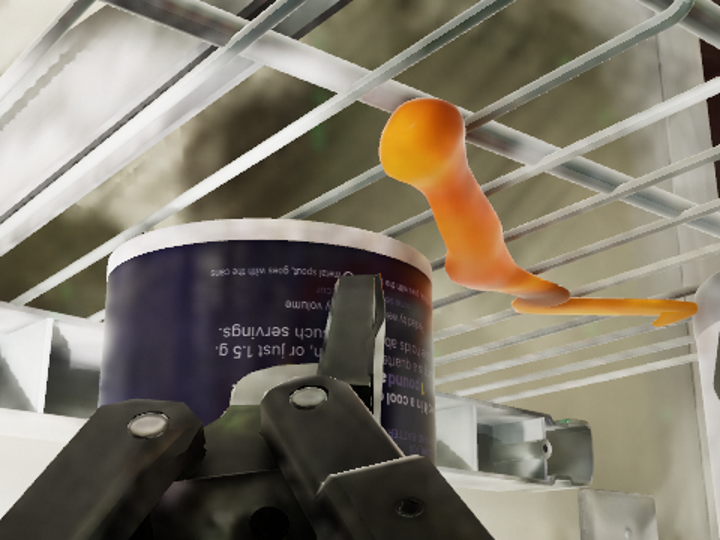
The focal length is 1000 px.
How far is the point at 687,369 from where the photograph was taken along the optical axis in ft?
2.294

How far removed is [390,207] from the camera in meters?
0.558

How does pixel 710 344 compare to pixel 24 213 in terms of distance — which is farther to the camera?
pixel 710 344

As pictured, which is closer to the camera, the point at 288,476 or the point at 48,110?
the point at 288,476

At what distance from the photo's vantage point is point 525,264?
61.9 centimetres

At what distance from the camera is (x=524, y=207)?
0.632 meters

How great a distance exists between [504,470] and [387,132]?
0.338m

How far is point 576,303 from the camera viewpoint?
29.3 centimetres

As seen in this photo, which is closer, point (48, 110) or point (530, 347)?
point (48, 110)

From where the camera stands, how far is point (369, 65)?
22.73 inches

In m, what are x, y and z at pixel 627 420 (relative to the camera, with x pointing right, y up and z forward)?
(0.172, -0.097, 0.642)

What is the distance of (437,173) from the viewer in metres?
0.188

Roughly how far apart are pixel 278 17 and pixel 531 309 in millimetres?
167

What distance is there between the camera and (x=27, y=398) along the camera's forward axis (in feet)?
1.009

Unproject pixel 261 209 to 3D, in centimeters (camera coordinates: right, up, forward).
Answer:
(-4.9, 3.0, 50.2)

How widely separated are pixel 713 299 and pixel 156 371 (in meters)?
0.152

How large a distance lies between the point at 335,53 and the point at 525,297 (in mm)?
307
